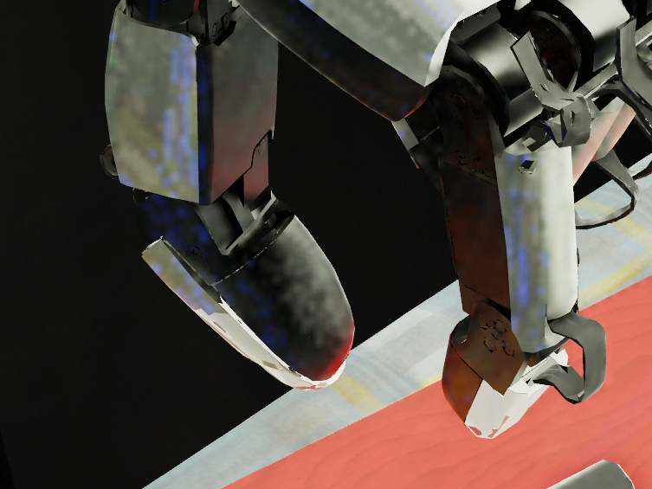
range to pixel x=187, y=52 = 53.2 cm
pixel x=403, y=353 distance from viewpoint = 75.6 cm
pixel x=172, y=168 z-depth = 54.6 cm
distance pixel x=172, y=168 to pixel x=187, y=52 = 2.8 cm
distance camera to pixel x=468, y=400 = 54.1 cm
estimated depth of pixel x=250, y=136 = 55.9 cm
